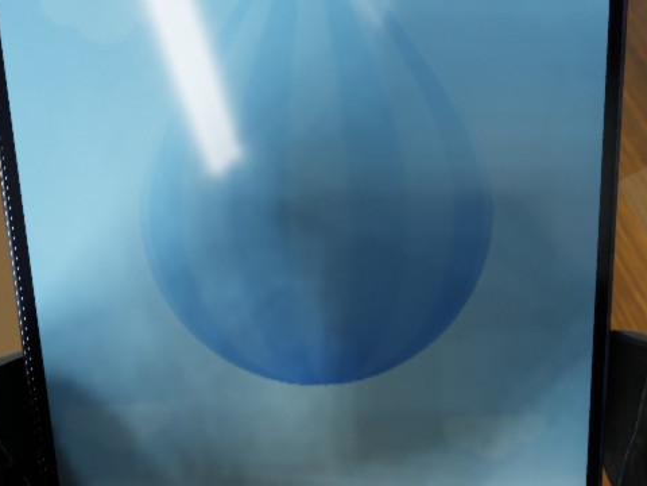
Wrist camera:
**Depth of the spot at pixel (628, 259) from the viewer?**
The depth is 16.2 centimeters.

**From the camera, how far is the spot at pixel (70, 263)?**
I'd say 6.2 centimeters.

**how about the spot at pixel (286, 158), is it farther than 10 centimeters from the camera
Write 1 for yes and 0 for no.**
0

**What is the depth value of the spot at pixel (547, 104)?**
Roughly 6.0 centimeters.

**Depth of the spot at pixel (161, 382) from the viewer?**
Roughly 6.5 centimeters.

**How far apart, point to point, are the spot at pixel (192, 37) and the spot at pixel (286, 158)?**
Just about 1.6 centimeters.

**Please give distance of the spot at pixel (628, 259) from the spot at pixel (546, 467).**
Estimated: 11.8 centimeters.

